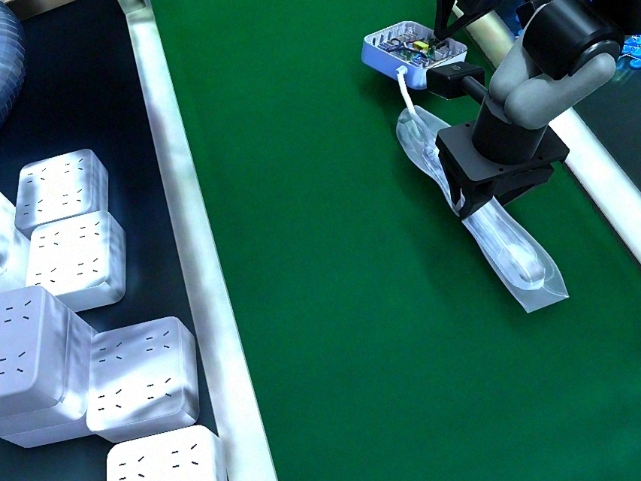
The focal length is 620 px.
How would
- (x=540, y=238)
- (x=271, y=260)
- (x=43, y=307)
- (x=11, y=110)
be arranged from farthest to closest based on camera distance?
(x=11, y=110) > (x=271, y=260) > (x=540, y=238) > (x=43, y=307)

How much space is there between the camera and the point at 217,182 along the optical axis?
748 millimetres

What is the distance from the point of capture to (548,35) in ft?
1.520

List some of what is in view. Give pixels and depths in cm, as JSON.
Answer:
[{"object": "clear bag", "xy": [530, 258], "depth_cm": 56.8}]

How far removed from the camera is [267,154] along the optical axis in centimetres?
75.8

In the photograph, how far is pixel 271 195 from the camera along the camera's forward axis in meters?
0.723

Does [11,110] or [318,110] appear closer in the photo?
[318,110]

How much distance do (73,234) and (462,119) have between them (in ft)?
1.531

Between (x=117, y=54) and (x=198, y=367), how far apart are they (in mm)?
522

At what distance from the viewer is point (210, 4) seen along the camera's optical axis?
936 millimetres

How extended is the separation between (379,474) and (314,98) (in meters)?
0.466

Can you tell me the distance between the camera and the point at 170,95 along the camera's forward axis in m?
0.830

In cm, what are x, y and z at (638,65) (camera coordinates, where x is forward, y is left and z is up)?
(71.3, -36.3, 20.1)

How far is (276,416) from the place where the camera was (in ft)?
1.916

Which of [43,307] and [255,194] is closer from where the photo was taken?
[43,307]

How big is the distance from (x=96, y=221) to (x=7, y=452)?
0.252 m

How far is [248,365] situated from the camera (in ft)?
2.022

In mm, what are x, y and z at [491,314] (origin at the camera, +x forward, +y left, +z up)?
(601, -165, -72)
